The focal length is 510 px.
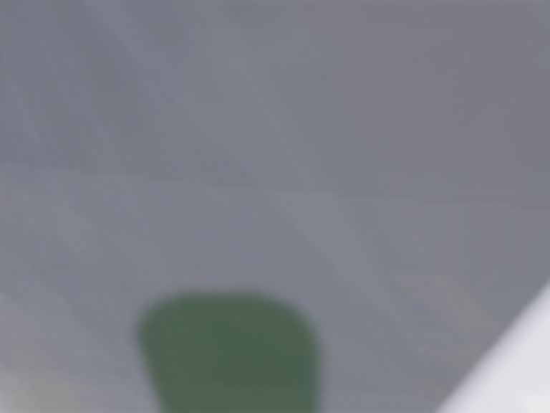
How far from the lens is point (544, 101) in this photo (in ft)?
0.074

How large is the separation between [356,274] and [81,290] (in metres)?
0.017

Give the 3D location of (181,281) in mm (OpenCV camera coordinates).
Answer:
(-6, 4, 30)

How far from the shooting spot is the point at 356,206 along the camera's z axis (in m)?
0.027

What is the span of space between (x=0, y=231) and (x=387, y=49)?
0.023 meters

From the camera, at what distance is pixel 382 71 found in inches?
0.87

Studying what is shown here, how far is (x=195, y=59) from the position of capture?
0.022 metres

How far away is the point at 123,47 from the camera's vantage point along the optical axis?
2.2 centimetres

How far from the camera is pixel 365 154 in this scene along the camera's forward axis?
0.025m

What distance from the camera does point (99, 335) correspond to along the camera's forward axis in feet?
0.111

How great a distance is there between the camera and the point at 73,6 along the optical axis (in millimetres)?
21

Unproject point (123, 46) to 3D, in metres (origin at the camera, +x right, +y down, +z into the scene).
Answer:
(-0.007, -0.007, 0.022)

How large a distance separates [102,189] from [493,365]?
2.7 centimetres

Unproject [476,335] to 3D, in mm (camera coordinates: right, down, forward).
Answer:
(13, 8, 32)

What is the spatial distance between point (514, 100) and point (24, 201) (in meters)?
0.025

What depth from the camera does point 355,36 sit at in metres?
0.021
